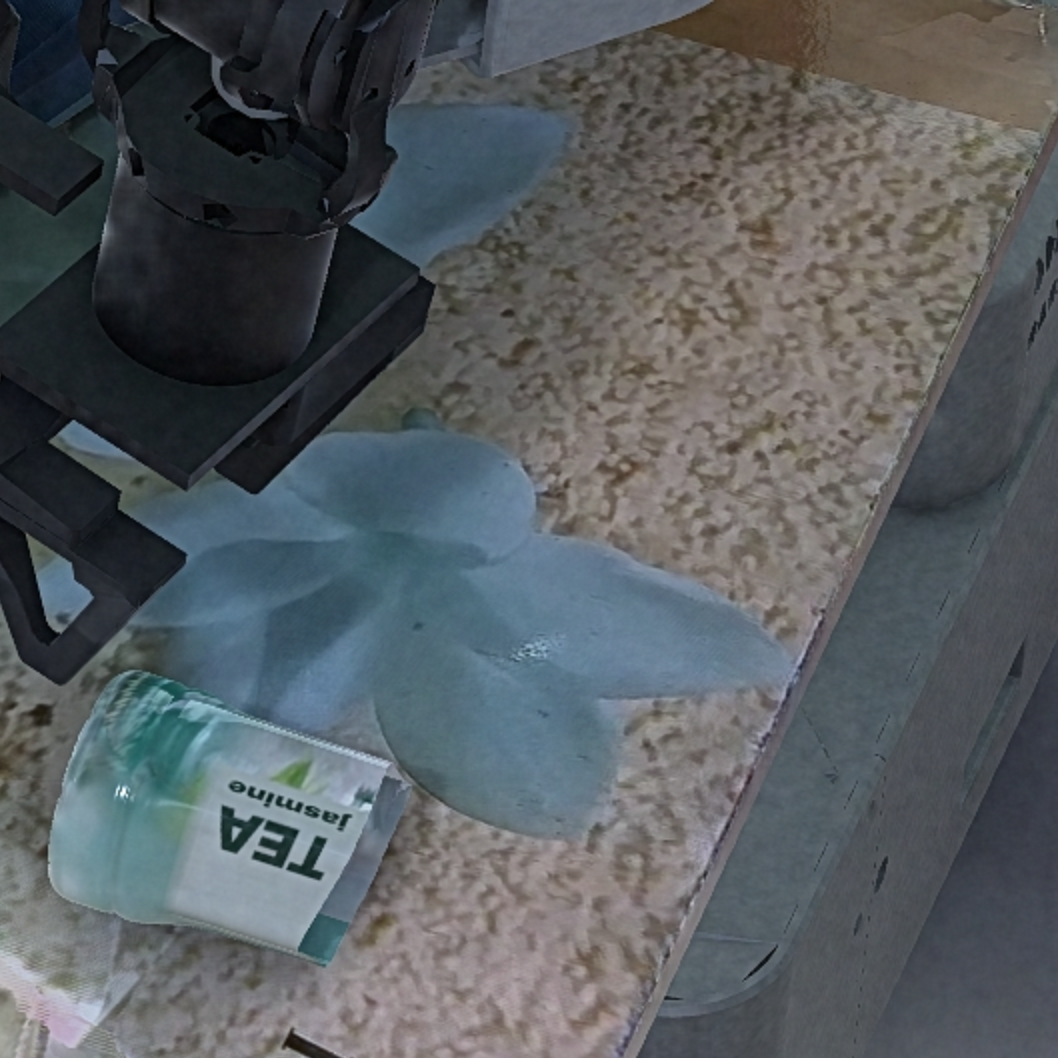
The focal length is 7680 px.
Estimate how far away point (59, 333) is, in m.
1.93
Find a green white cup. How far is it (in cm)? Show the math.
Pixel: (209, 785)
Endpoints: (186, 925), (260, 720)
Span in the image = sqrt((260 - 186)^2 + (925 - 720)^2) = 218 px
True span: about 5.9 cm
Depth = focal length * true span / span in the image = 7680 * 5.9 / 218 = 207.9 cm
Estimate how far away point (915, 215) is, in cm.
228.8
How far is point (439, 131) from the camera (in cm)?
230.8
